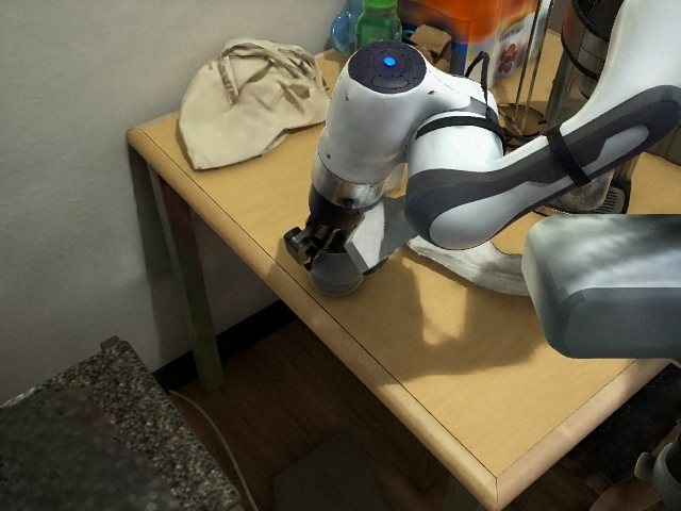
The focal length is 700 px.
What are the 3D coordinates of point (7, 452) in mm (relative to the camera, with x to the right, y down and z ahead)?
(-543, 322, 1150)

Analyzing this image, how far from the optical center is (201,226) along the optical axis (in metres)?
1.54

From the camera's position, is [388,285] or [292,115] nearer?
[388,285]

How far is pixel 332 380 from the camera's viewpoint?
182.0 cm

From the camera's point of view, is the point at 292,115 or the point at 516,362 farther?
the point at 292,115

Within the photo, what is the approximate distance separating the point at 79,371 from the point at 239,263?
52.2 cm

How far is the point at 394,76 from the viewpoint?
2.098ft

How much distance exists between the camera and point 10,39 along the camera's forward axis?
1.06 meters

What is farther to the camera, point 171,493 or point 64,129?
point 64,129

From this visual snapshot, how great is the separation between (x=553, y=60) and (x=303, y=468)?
1057 millimetres

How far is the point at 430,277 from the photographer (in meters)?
1.02

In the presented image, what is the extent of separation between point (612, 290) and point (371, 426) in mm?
1573

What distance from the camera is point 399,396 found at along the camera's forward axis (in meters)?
0.88

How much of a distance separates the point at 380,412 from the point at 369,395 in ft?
0.18

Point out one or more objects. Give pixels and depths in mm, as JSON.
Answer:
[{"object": "metal paper towel holder", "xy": [515, 109], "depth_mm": 1261}, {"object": "beige cloth bag", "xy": [213, 125], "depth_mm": 1183}]

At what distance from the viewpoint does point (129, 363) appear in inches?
50.22

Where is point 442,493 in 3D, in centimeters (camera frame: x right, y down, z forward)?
(23.2, 54.2, 160.4)

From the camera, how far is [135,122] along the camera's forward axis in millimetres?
1282
